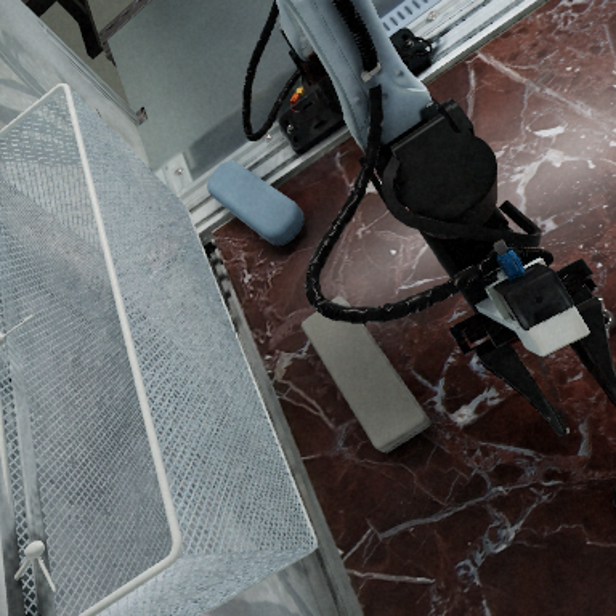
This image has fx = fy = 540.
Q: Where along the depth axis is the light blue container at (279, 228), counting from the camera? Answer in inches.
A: 26.4in
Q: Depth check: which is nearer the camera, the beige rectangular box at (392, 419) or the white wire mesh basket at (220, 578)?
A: The white wire mesh basket
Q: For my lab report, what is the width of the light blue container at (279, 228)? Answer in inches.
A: 2.2in
